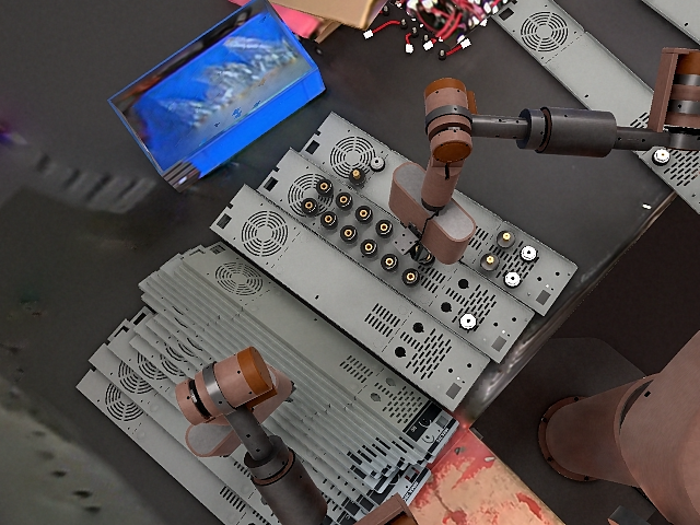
Could you figure out which of the blue bin located at 231,61 and point 619,492 is farther away?
Options: the blue bin located at 231,61 | point 619,492
point 619,492
Check whether the distance from the camera to point 92,396 exceeds 2000mm.
Options: Yes | No
No
What's the z-distance of the grey chassis located at 537,299 from the camera?
Options: 10203mm | 1125mm | 4893mm | 2347mm
1125mm
depth from camera for point 479,242
Options: 1984mm | 1166mm
1166mm
I need to know which of point 401,246 and point 587,58 is farther from the camera.
Options: point 587,58 | point 401,246
point 587,58
500mm: is point 264,523 farther than that from the camera?
Options: Yes | No
Yes
